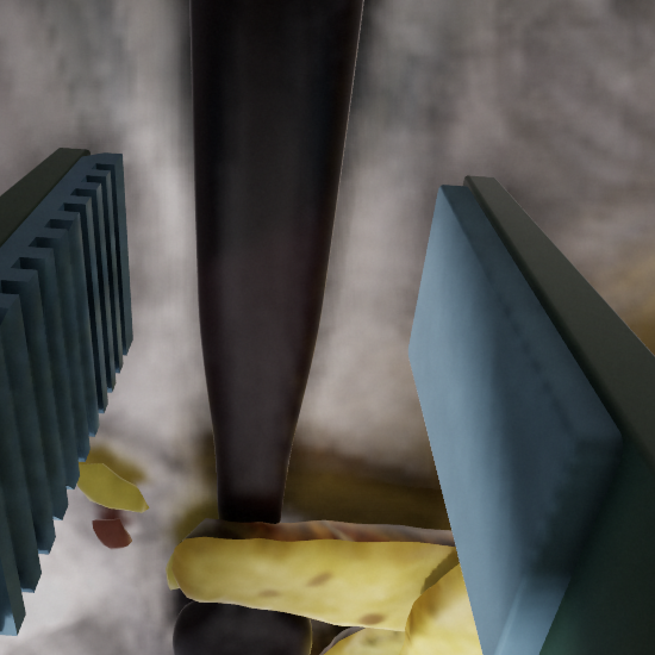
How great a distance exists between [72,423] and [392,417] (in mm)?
80

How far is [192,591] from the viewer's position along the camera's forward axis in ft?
0.445

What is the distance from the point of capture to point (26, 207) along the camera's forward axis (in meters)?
0.061

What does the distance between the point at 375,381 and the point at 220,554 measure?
0.044 meters

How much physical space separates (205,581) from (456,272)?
0.091m

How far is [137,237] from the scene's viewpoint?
0.105m

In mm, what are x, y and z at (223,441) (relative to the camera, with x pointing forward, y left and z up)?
(122, 18, -20)

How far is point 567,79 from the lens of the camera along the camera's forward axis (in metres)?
0.090

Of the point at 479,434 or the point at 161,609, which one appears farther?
the point at 161,609

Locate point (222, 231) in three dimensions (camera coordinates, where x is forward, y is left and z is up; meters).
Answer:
(0.094, 0.014, 0.013)

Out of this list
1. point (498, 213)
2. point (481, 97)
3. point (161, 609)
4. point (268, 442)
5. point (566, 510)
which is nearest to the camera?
point (566, 510)

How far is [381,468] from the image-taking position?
144 millimetres

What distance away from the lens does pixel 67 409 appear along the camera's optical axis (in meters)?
0.061

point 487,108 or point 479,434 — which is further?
point 487,108

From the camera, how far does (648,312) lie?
0.116 meters

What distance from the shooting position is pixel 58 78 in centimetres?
9.0

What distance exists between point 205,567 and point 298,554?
0.018m
